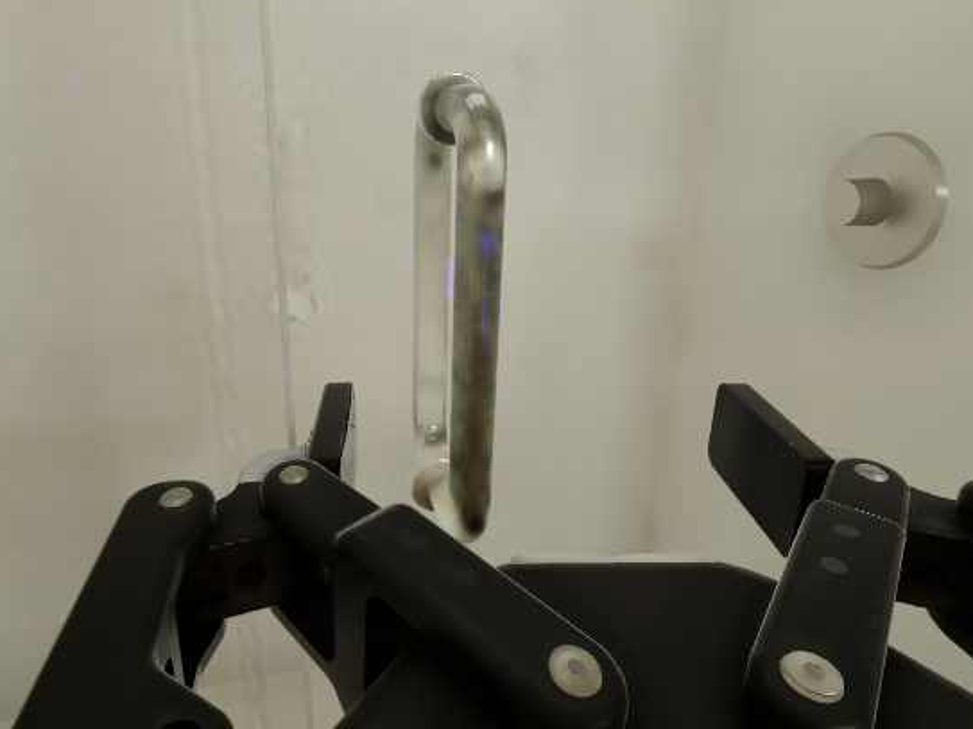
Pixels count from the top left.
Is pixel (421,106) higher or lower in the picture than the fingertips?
higher

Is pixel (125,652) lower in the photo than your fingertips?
yes

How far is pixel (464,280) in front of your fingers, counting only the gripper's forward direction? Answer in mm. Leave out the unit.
108

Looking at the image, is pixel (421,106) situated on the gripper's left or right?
left

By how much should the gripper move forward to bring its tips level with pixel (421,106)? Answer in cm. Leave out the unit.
15

